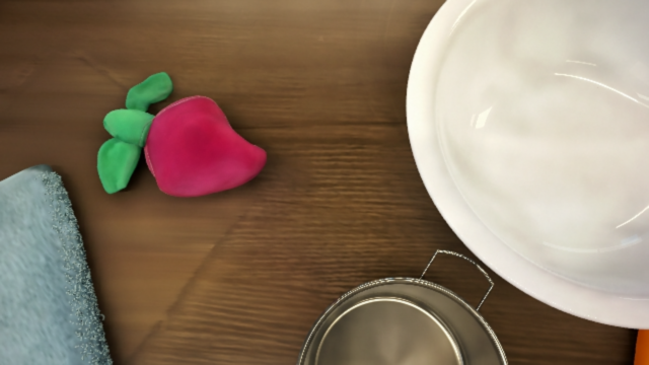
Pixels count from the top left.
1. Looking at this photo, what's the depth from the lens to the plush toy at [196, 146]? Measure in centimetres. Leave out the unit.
27.0
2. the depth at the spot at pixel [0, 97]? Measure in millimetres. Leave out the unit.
327
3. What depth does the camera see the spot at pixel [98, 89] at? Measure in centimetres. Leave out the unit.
32.7
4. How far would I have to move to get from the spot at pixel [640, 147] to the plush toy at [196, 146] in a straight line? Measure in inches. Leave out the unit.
10.8
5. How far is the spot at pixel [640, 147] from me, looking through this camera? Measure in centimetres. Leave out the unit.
30.0
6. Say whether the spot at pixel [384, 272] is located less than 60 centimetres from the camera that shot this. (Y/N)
Y
